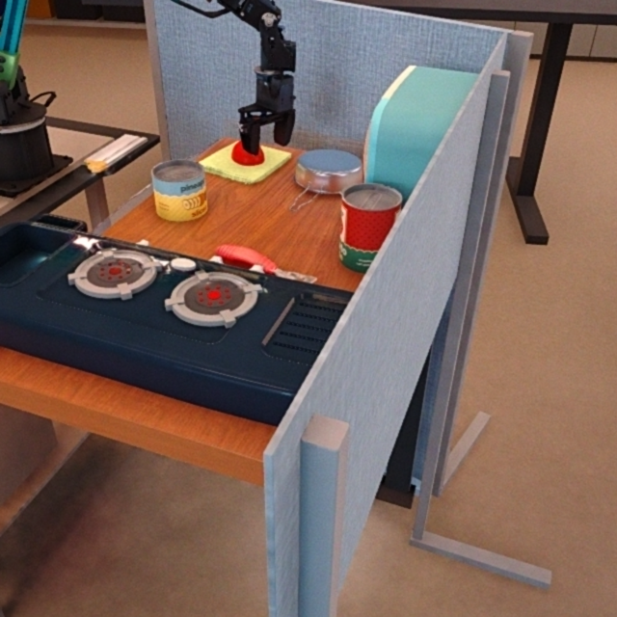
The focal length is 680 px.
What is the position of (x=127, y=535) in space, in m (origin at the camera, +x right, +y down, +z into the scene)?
(-0.351, 0.441, 1.313)

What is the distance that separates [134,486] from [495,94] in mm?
1051

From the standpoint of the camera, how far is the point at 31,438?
3.881ft

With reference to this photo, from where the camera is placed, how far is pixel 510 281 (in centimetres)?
206.1

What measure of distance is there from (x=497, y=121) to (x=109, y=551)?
3.378 feet

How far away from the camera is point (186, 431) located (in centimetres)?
56.4

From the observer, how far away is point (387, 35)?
973 millimetres

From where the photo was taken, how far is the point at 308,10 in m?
1.028

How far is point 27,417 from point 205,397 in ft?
2.339

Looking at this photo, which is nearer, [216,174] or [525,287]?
[216,174]

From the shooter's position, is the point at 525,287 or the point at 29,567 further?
the point at 525,287

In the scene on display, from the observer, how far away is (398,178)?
2.535 ft

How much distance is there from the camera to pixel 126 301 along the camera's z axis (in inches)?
25.34

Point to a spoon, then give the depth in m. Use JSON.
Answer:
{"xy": [246, 254], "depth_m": 0.762}

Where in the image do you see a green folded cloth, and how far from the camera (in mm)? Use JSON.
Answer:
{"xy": [220, 166], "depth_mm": 974}

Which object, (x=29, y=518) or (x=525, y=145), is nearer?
(x=29, y=518)

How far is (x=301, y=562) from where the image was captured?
37.4cm

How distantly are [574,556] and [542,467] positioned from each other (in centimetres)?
22.0

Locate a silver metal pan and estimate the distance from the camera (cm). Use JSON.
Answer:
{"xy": [347, 172], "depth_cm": 90.8}

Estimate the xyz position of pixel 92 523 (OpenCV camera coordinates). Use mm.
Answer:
(-427, 424, 1335)
